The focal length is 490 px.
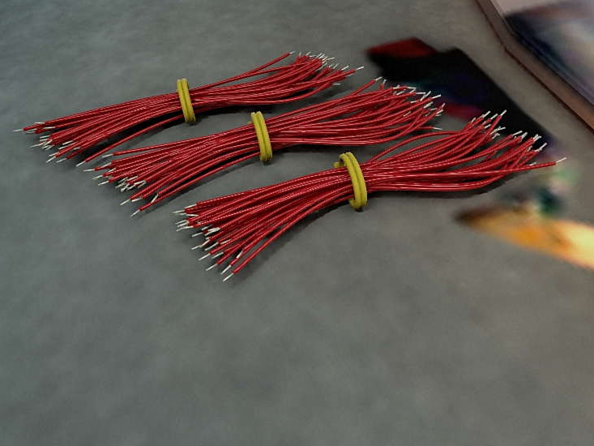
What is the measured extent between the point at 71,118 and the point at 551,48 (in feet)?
0.83

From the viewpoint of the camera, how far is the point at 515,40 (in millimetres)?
265

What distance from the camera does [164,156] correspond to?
229 millimetres

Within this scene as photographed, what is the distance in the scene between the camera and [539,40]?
0.845ft

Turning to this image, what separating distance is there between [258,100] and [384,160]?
0.260 ft

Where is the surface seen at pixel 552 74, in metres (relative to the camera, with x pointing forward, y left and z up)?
(0.244, -0.128, 0.074)

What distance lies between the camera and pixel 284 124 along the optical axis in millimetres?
235

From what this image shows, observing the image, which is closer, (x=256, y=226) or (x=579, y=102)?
(x=256, y=226)

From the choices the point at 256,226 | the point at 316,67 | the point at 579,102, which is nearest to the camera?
the point at 256,226

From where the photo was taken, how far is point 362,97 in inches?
9.96

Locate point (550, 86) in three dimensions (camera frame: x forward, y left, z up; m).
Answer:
(0.248, -0.129, 0.069)

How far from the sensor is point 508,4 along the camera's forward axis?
0.28 metres

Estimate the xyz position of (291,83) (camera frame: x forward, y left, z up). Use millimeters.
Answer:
(259, 3, 74)

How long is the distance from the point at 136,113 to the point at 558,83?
0.703 feet

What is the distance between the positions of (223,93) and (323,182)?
8.5cm

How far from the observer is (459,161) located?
0.21 metres

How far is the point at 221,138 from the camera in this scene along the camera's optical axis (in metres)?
0.23

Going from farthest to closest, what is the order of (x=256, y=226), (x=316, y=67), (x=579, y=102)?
(x=316, y=67) > (x=579, y=102) > (x=256, y=226)

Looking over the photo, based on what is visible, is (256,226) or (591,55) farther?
(591,55)

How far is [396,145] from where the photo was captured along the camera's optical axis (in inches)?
8.75

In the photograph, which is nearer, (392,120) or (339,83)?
(392,120)

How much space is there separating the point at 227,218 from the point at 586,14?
0.23 m
